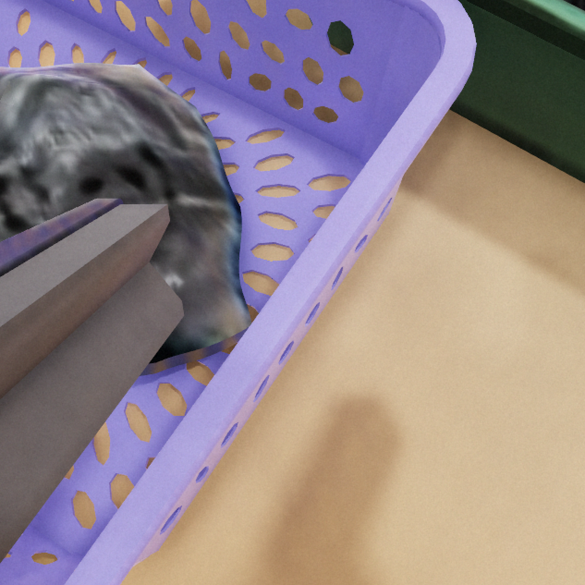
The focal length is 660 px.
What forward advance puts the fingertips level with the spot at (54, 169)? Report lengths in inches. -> About 3 inches.
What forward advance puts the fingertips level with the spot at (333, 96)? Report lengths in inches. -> About 4 inches.
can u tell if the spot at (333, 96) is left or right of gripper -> The spot at (333, 96)? left.
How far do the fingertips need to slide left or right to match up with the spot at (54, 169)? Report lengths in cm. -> It's 9 centimeters left.
